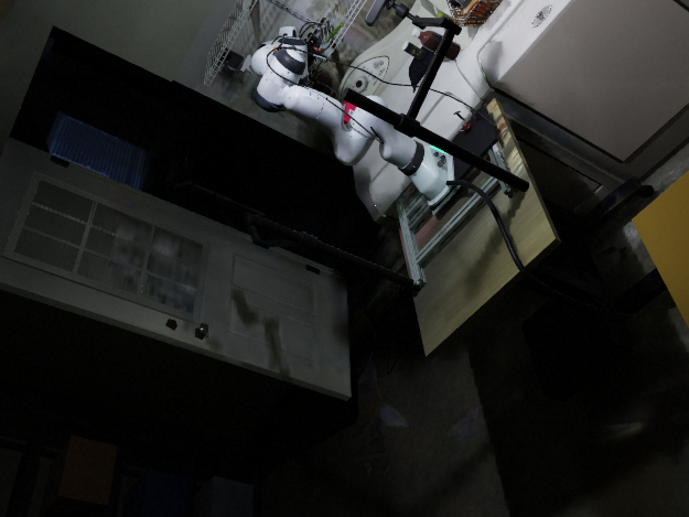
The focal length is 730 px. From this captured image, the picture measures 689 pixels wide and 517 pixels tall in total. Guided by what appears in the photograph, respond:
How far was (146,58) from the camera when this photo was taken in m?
3.38

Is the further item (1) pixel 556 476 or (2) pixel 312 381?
(2) pixel 312 381

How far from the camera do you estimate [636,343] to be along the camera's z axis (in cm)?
271.2

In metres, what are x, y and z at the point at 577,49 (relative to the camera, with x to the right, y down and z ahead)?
(0.797, -0.718, 2.497)

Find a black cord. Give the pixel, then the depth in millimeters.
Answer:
[470, 185], 2397 millimeters

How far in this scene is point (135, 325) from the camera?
135.41 inches

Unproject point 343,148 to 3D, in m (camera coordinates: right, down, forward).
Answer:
(-0.004, -0.373, 2.465)

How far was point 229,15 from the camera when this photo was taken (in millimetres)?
3229

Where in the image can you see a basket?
(474, 22)

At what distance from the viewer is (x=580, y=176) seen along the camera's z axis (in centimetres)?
291.3

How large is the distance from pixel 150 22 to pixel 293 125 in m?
0.84

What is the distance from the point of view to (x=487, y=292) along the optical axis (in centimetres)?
222.3

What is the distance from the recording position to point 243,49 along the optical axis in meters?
3.40

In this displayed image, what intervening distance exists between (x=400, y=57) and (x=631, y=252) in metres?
1.25

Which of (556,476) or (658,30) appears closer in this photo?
(658,30)

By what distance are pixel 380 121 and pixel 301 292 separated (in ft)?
6.29

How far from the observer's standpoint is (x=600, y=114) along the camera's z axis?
106.26 inches

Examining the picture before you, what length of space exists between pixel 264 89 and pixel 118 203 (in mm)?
1721
